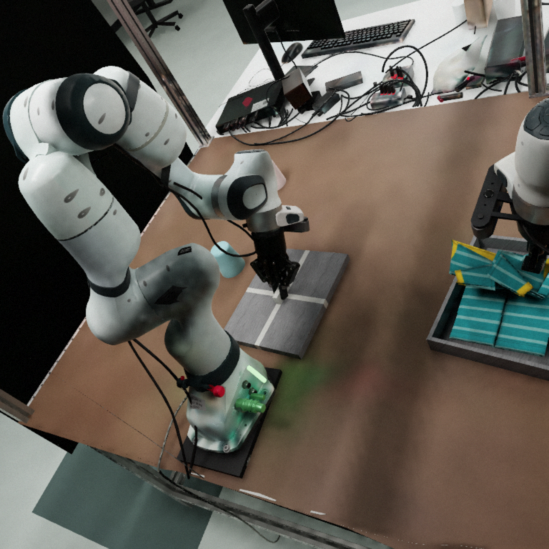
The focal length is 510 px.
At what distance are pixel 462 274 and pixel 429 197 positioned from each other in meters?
0.361

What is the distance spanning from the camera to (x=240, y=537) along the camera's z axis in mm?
1693

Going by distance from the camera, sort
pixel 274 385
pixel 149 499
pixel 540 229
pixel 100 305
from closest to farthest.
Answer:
pixel 540 229 < pixel 100 305 < pixel 274 385 < pixel 149 499

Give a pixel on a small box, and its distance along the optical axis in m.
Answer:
(300, 84), 1.758 m

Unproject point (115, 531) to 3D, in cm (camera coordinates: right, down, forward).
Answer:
(-59.3, 95.9, 190.5)

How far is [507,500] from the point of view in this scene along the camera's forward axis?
2.630 feet

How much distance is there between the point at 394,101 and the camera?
1.618 meters

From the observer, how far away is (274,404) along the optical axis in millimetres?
1097

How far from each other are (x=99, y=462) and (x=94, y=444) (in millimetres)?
1033

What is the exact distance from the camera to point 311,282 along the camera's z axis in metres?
1.255

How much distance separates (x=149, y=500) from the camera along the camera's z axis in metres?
1.932

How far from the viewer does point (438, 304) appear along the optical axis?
1.085 meters

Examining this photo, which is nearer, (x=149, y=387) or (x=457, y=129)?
(x=149, y=387)

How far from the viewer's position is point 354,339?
1.117 metres

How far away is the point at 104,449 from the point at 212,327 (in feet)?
1.609

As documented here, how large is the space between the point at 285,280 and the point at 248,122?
0.949 metres

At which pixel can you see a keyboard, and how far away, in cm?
(339,45), 203.0 cm

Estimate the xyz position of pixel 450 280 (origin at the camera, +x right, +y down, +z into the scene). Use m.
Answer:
(0.383, 0.013, 1.111)

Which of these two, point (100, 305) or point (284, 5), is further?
point (284, 5)
